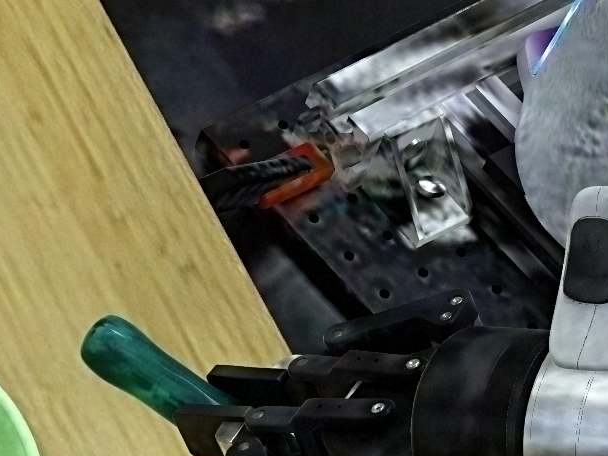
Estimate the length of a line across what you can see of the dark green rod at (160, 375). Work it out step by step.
Real span ≈ 2.1 cm
Opposite edges: (142, 402), (173, 358)
Apparent span = √((173 - 142)² + (402 - 358)²) = 54 px
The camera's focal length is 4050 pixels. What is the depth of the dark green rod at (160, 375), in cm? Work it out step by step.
Depth = focal length × real span / apparent span = 4050 × 2.1 / 54 = 157.5 cm
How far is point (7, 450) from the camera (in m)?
1.594
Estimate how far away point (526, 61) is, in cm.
188.0
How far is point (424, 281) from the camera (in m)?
1.852
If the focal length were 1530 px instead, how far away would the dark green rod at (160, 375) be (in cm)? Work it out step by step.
Depth = focal length × real span / apparent span = 1530 × 2.1 / 54 = 59.5 cm
